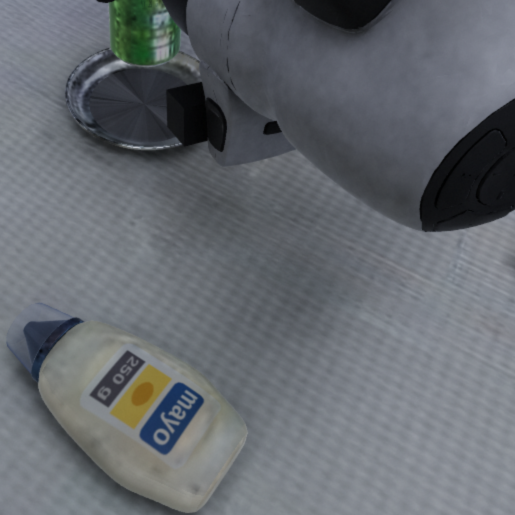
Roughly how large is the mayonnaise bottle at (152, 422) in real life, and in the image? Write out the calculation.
Physical size ~ 11.9 cm
Endpoints: (48, 353), (226, 472)
Apparent size = sqrt((226 - 48)**2 + (472 - 353)**2) = 214 px
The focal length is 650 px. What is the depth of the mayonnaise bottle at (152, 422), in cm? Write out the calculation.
Distance = focal length * physical size / apparent size = 650 * 11.9 / 214 = 36.1 cm
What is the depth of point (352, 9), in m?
0.219
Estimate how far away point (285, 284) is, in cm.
46.8
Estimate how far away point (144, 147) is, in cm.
51.9
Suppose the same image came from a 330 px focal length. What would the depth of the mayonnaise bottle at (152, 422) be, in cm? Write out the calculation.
Distance = focal length * physical size / apparent size = 330 * 11.9 / 214 = 18.4 cm
